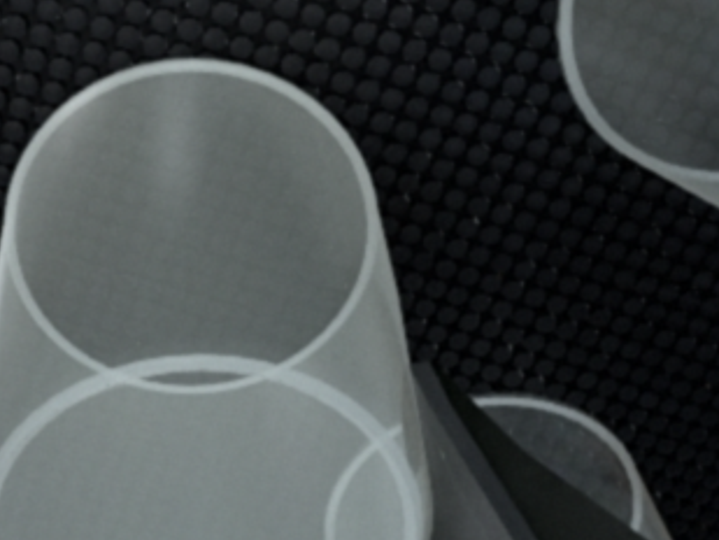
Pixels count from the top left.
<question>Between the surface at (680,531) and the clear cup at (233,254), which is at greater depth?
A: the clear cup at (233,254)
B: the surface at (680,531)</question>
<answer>B: the surface at (680,531)</answer>
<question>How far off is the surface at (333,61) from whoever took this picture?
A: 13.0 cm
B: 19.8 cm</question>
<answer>B: 19.8 cm</answer>
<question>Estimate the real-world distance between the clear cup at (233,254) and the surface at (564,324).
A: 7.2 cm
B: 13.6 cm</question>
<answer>B: 13.6 cm</answer>
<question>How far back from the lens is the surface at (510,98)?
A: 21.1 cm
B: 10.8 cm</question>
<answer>A: 21.1 cm</answer>
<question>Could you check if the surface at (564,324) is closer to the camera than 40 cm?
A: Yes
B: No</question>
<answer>A: Yes</answer>
